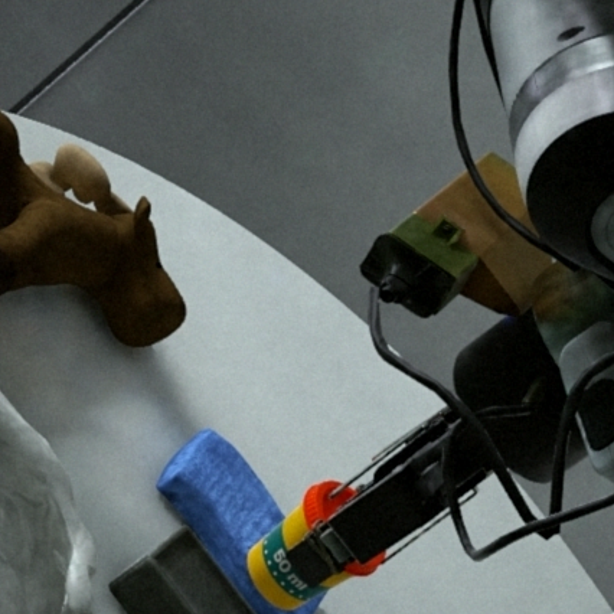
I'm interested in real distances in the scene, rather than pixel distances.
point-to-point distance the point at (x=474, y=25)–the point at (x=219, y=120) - 0.7 ft
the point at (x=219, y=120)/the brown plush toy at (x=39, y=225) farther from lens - the point at (x=219, y=120)
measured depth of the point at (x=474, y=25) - 6.9 ft
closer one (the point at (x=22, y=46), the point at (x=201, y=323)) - the point at (x=201, y=323)
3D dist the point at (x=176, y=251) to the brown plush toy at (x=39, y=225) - 0.7 ft
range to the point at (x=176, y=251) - 5.6 ft
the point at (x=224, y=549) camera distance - 5.1 ft
